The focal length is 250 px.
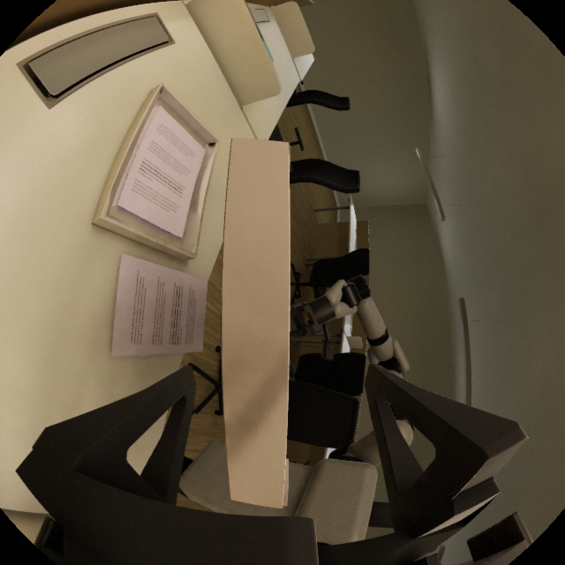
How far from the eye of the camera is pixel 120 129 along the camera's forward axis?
395 millimetres

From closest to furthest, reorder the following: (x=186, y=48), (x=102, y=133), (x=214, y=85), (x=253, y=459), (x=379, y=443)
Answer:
(x=379, y=443) → (x=253, y=459) → (x=102, y=133) → (x=186, y=48) → (x=214, y=85)

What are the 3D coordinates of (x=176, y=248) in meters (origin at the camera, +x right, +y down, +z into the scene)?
(-0.245, -0.078, 0.534)

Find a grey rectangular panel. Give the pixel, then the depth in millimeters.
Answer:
[172,41], 455 millimeters

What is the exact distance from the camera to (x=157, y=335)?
0.52 m

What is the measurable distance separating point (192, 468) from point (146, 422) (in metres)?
0.55

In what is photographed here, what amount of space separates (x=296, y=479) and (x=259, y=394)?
0.42 metres

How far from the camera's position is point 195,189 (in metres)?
0.64

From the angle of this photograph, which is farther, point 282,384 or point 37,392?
point 37,392

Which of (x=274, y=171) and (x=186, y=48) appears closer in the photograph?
(x=274, y=171)

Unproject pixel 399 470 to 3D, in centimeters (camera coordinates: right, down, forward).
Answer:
(4.7, 7.5, 7.2)

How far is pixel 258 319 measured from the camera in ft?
0.50

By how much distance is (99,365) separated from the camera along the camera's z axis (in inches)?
14.79

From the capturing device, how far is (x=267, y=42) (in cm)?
109.0

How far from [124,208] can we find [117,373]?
1.132ft

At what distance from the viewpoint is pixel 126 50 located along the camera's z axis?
1.091 ft

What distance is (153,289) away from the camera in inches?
20.22

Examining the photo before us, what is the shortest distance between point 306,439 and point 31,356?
1847 mm
